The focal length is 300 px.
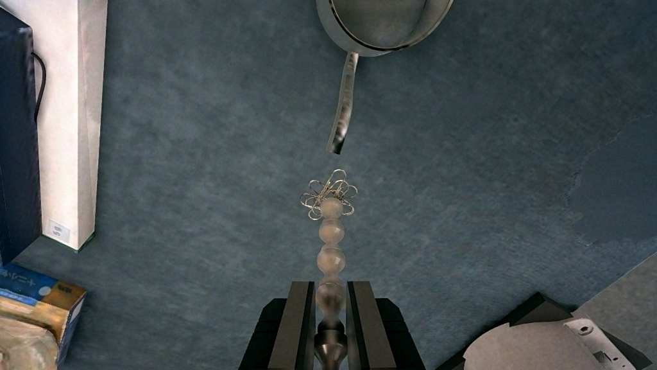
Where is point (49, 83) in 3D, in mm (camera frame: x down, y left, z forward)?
(-73, 199, 213)

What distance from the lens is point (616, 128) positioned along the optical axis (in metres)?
0.251

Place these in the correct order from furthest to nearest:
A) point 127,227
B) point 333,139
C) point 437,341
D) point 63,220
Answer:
point 437,341 → point 127,227 → point 63,220 → point 333,139

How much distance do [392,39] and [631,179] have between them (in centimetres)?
25.8

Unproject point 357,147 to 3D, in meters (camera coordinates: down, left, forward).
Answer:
(-0.033, -0.025, 0.259)

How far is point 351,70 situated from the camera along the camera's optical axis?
0.200 meters

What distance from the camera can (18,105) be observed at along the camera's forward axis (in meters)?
0.208

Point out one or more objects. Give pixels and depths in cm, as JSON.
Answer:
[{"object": "metal gooseneck pitcher", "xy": [396, 27], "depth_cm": 21.6}, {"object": "beaded rod", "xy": [331, 336], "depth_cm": 8.6}]

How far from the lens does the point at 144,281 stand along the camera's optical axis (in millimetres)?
329

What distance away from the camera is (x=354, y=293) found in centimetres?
8.2

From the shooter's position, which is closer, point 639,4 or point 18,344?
point 639,4

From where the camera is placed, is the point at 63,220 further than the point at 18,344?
No

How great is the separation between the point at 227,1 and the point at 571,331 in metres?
0.458

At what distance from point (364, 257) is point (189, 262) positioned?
185 millimetres

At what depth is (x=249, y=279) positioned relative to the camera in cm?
32.8

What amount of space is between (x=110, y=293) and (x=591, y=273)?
53.4cm

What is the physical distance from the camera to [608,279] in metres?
0.329

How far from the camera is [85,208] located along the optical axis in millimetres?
271
